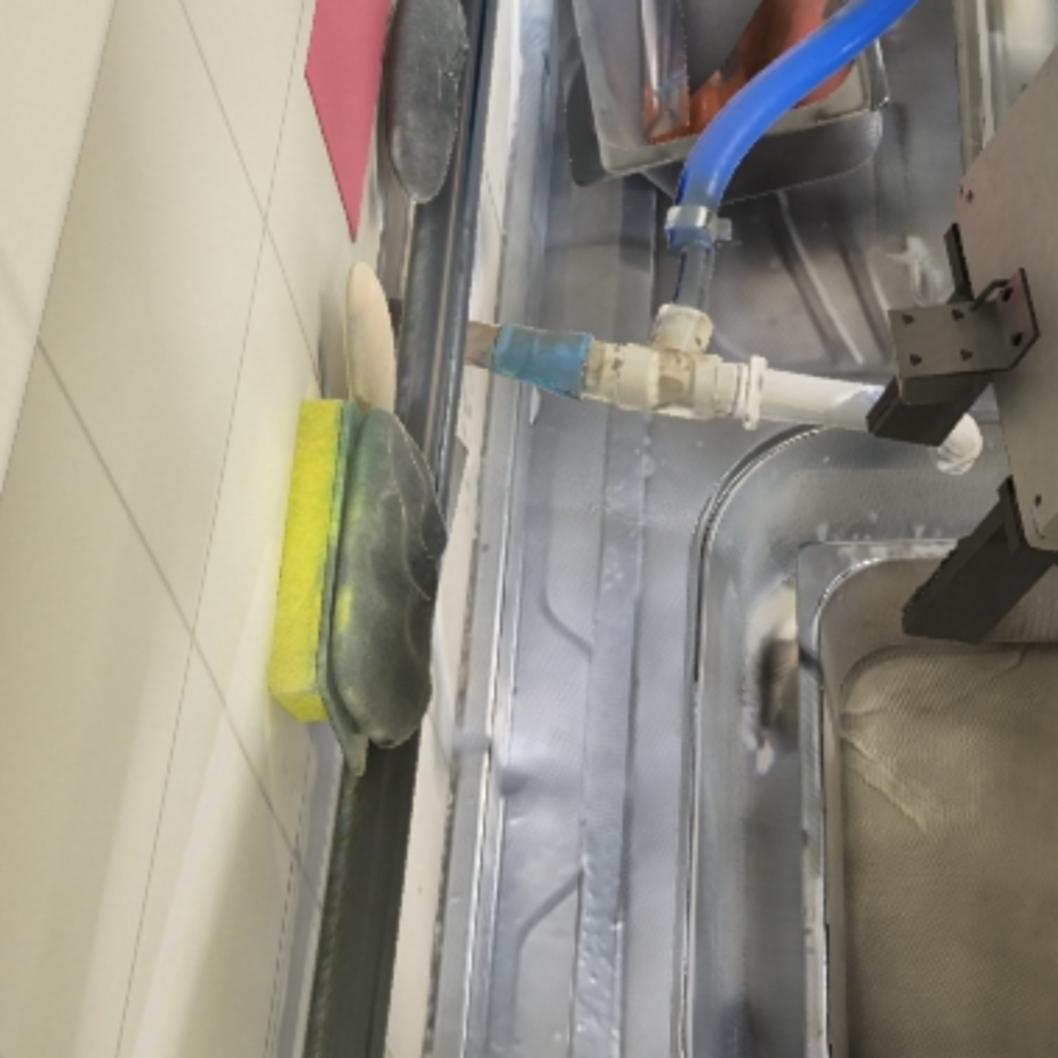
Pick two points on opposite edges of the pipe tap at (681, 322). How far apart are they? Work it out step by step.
True size ≈ 7.6 cm
Edges: (666, 412), (695, 240)
Size in pixels = sqrt((695 - 666)^2 + (412 - 240)^2) = 174 px
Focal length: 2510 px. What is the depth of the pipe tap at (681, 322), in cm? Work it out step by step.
Distance from the camera = focal length * true size / size in pixels = 2510 * 7.6 / 174 = 109.6 cm
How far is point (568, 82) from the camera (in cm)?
137.8
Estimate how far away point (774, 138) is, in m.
1.350
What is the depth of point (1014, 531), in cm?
77.1
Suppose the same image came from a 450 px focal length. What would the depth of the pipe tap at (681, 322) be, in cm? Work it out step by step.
Distance from the camera = focal length * true size / size in pixels = 450 * 7.6 / 174 = 19.7 cm
